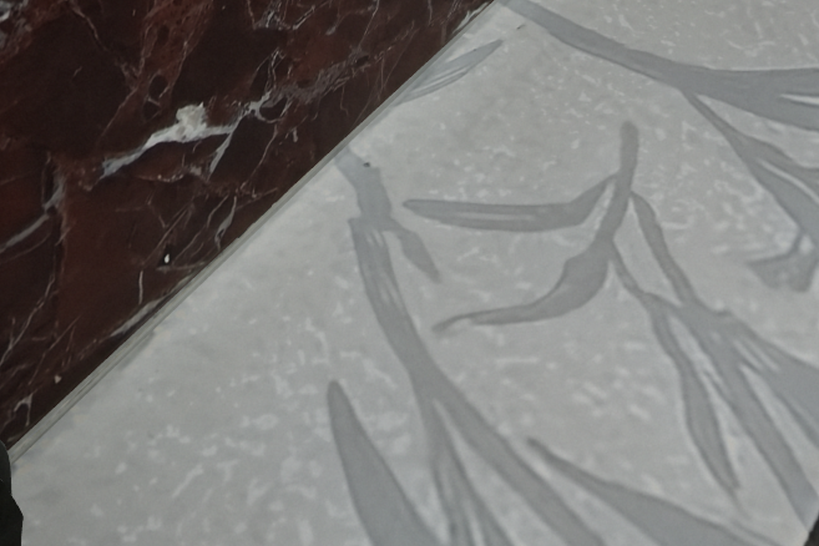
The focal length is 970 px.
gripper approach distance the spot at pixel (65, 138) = 34 cm
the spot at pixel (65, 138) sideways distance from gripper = left by 17 cm
